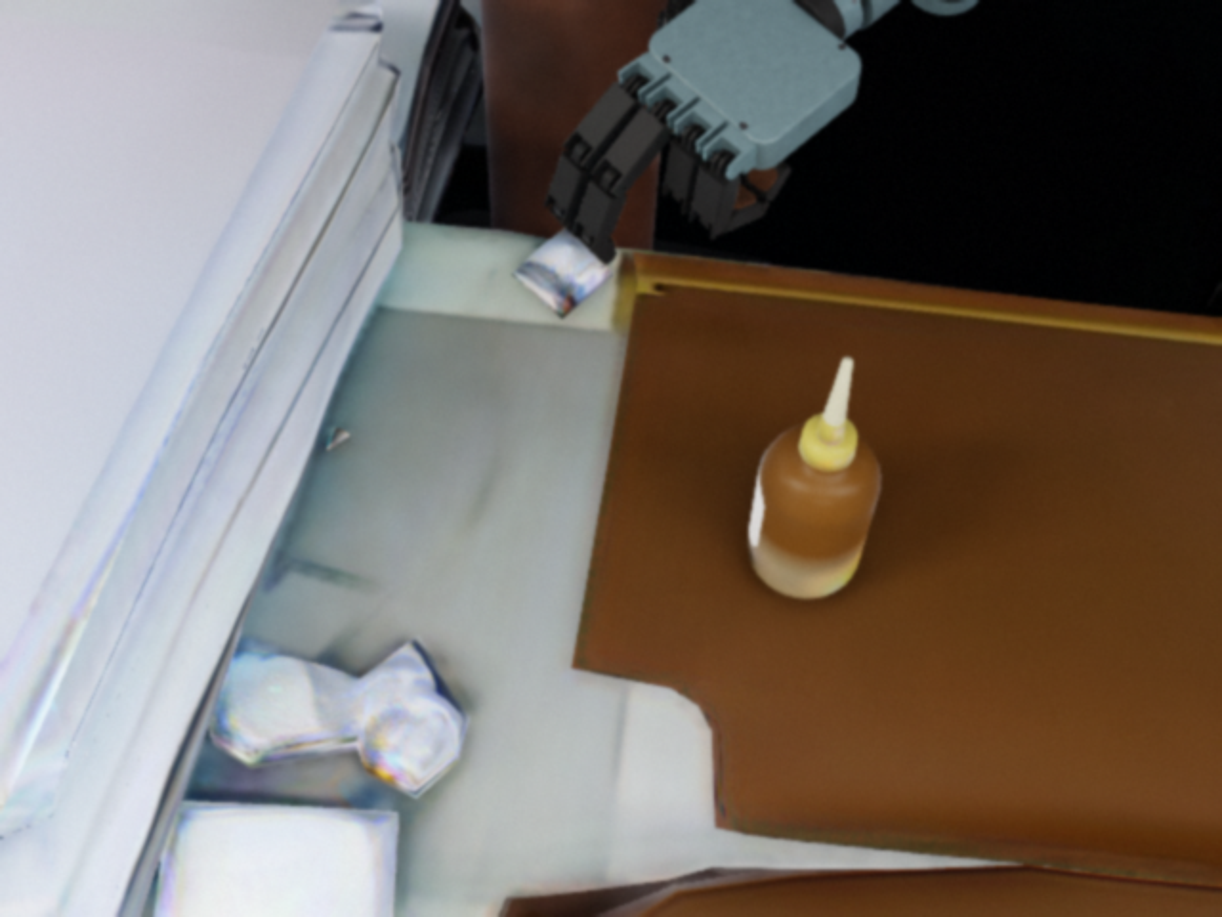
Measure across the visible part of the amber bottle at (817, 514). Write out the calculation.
True span ≈ 6.6 cm
Edges: (754, 499), (868, 526)
Span in pixels = √((868 - 754)² + (526 - 499)²) = 117 px
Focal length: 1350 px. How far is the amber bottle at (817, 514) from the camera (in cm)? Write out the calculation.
Distance = focal length × true span / span in pixels = 1350 × 6.6 / 117 = 76.2 cm
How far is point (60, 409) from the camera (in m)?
0.64
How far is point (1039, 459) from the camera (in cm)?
88.5
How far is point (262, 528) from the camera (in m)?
0.76
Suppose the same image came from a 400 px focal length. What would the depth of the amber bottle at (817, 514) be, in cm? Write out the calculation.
Distance = focal length × true span / span in pixels = 400 × 6.6 / 117 = 22.6 cm
